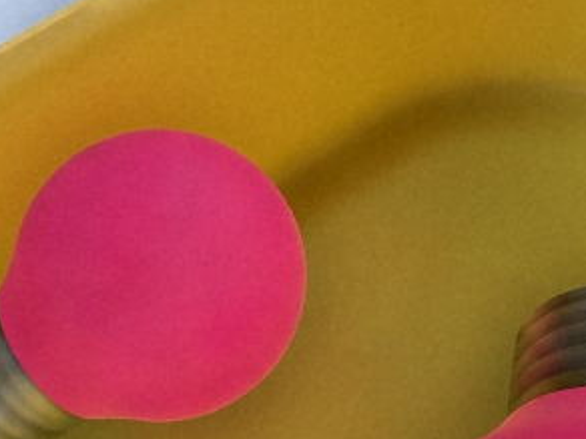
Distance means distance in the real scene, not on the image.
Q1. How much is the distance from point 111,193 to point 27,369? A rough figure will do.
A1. 3 cm.

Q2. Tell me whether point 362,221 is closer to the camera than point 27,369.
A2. No.

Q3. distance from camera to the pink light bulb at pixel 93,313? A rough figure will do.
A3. 7 cm.

